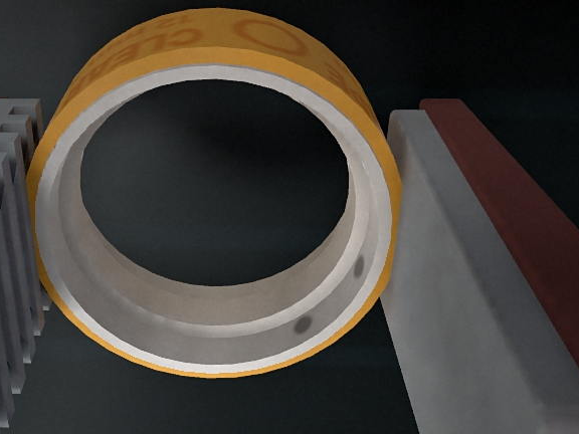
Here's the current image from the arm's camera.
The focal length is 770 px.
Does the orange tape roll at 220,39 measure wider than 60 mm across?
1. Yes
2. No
2
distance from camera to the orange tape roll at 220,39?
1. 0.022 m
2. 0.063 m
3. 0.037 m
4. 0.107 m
2
